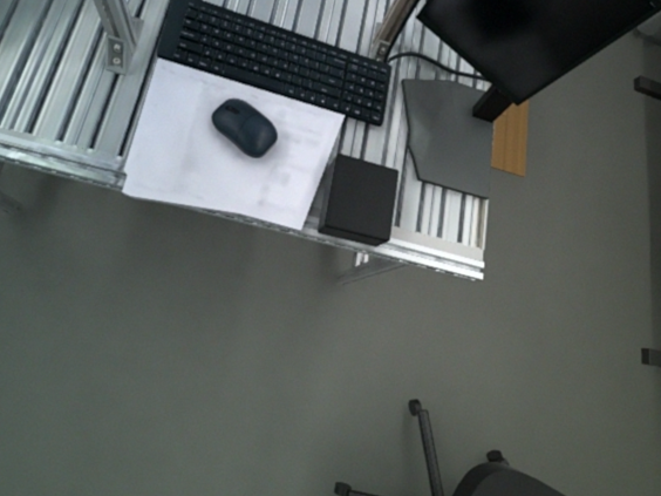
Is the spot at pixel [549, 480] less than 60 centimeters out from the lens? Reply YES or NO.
NO
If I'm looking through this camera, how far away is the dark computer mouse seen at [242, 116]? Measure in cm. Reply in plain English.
I'd say 52.8 centimeters.
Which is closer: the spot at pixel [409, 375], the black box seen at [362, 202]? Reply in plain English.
That's the black box seen at [362, 202].
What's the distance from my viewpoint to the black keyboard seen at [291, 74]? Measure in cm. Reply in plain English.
Looks like 60.3 centimeters.
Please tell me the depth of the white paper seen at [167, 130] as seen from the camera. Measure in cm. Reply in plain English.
It's about 52.9 centimeters away.
